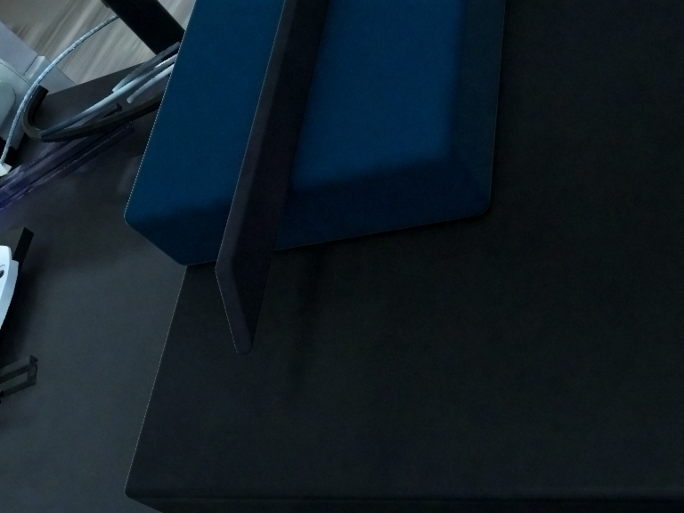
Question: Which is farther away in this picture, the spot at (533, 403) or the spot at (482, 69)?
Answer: The spot at (482, 69).

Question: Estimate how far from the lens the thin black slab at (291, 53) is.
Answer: Approx. 38 centimeters.

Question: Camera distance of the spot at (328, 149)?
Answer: Approx. 36 centimeters.

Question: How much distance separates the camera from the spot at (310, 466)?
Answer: Approx. 35 centimeters.

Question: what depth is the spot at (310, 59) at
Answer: Approx. 39 centimeters.

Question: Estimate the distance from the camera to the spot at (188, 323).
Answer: Approx. 43 centimeters.

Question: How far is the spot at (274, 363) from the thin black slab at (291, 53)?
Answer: Approx. 14 centimeters.

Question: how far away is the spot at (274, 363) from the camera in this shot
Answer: Approx. 38 centimeters.

